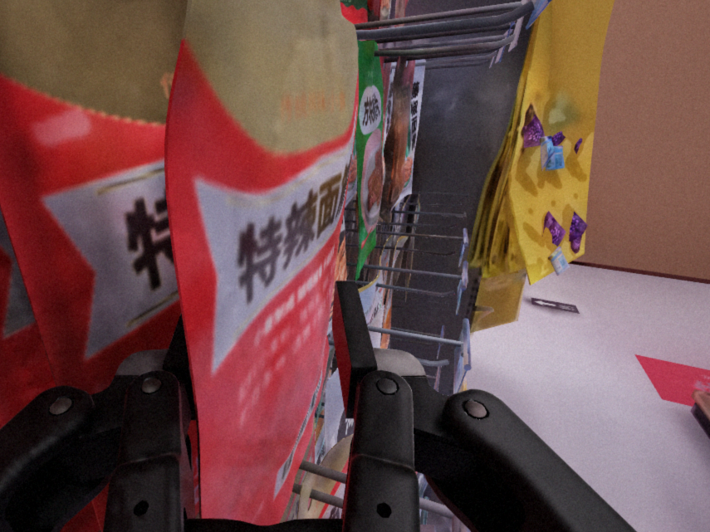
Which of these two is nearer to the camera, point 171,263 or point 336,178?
point 171,263

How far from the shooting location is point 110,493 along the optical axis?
0.060 meters

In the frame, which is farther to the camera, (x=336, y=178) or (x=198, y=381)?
(x=336, y=178)

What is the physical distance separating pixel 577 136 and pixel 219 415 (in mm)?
1136

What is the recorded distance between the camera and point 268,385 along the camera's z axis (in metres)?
0.138

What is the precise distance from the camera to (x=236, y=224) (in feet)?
0.296

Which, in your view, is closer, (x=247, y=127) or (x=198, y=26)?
(x=198, y=26)

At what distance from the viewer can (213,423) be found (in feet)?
0.307

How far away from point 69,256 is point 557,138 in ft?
3.598

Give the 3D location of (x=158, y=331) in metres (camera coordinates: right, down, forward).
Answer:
(-0.065, 0.021, 0.118)

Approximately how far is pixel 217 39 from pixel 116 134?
0.053 meters

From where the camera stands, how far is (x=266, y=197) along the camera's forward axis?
102mm

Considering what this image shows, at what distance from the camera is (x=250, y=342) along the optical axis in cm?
11.6

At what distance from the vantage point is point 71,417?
7.4 centimetres

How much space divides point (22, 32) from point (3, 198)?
0.034 meters

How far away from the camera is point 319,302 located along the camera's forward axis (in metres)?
0.181

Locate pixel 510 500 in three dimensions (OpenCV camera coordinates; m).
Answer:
(0.031, 0.050, 0.094)

